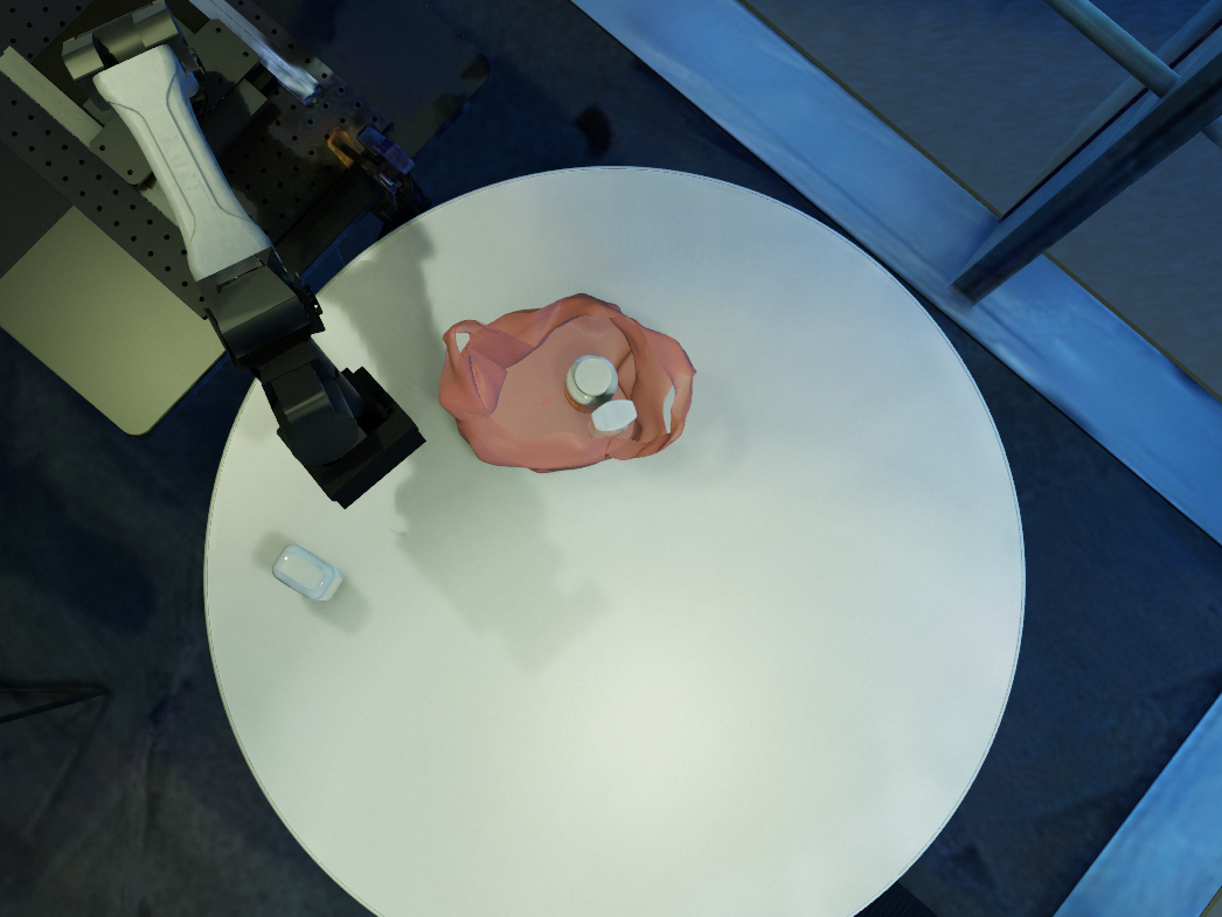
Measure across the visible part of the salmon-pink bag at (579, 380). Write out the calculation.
Physical span ≈ 26.4 cm
Opposite edges: (441, 406), (690, 360)
Apparent span = √((690 − 441)² + (406 − 360)²) = 253 px
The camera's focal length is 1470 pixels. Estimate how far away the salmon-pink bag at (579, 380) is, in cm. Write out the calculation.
Depth = focal length × physical span ÷ apparent span = 1470 × 26.4 ÷ 253 = 153.4 cm
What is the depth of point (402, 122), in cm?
167.0
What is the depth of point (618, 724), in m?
1.599
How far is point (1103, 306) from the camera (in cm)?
280.1
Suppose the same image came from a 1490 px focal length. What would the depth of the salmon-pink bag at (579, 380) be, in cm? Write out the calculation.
Depth = focal length × physical span ÷ apparent span = 1490 × 26.4 ÷ 253 = 155.5 cm
